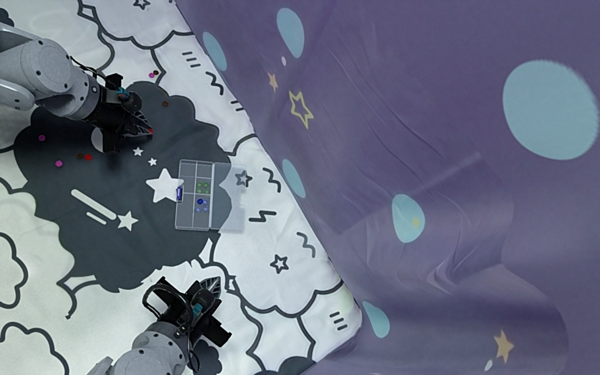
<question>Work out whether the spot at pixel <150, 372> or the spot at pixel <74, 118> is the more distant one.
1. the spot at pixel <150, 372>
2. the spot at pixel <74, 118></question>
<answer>2</answer>
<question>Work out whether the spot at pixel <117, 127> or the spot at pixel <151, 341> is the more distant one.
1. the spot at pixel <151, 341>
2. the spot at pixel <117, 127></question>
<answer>2</answer>
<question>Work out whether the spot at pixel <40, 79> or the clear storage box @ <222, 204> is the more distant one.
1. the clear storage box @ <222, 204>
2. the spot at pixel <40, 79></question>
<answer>1</answer>
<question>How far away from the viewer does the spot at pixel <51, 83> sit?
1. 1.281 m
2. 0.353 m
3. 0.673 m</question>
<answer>3</answer>
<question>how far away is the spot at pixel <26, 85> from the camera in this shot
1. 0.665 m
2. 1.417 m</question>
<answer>1</answer>
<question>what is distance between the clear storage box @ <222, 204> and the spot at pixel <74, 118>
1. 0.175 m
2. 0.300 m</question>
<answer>2</answer>
